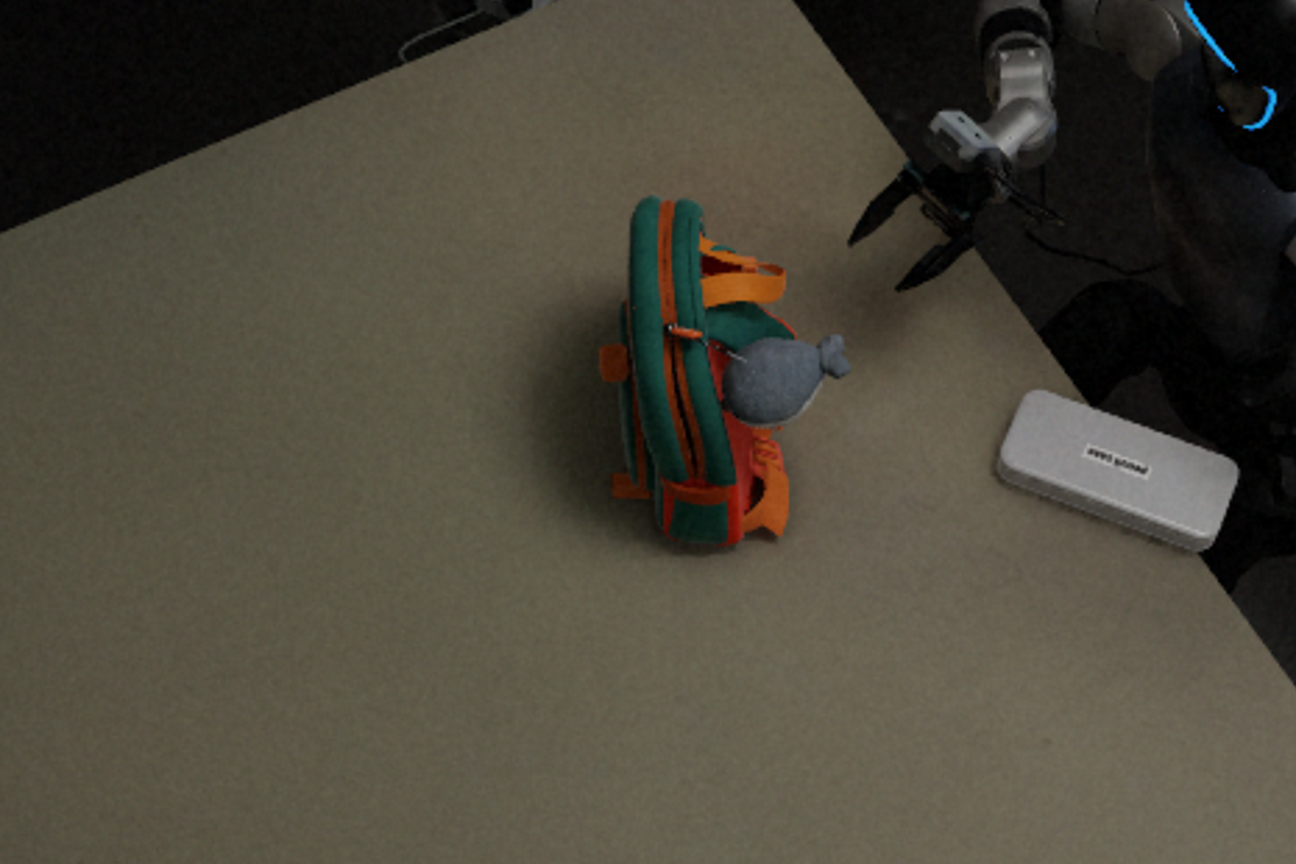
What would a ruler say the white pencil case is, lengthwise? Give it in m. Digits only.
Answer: 0.20
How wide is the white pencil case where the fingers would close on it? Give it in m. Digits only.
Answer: 0.09
